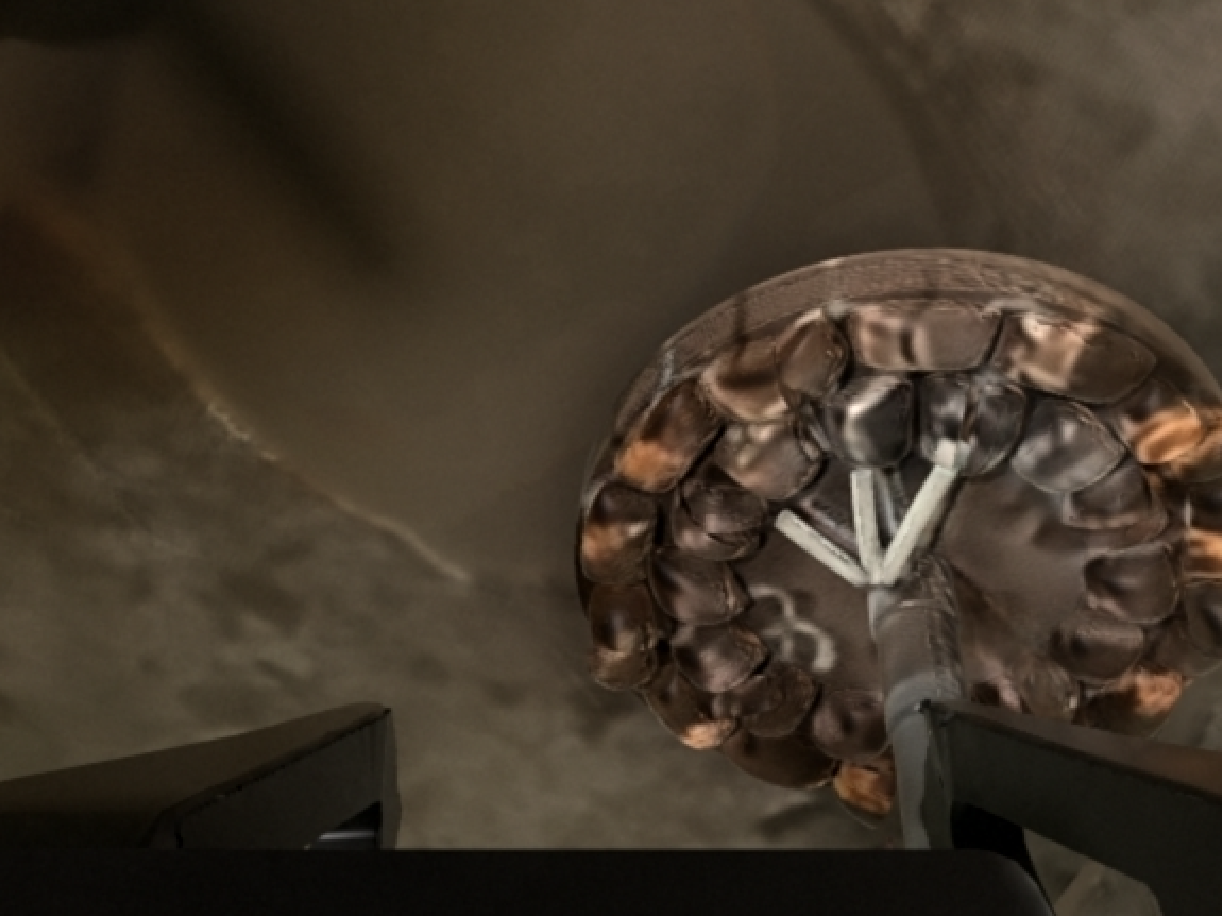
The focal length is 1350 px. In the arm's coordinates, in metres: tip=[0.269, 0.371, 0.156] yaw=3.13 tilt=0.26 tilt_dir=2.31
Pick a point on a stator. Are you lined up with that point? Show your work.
Stator: at (838, 451)
Spot straight below the gripper: (502, 298)
Error right in the picture ≈ 0.059 m
Error up in the picture ≈ -0.018 m
Picture right, in the arm's axes = (cos(yaw), sin(yaw)) = (cos(3.13), sin(3.13)) = (-1.000, 0.012)
Picture up, in the arm's axes = (-sin(yaw), cos(yaw)) = (-0.012, -1.000)
Move = error right · picture right + error up · picture up = 0.059 · (-1.000, 0.012) + (-0.018) · (-0.012, -1.000) = (-0.059, 0.019) m
Goal = tip + move = (0.269, 0.371) + (-0.059, 0.019) = (0.210, 0.390) m
Distance to move = √((-0.059)² + 0.019²) = 0.062 m
Lined up (within 0.02 m)? 0.062 ≥ 0.02, so no
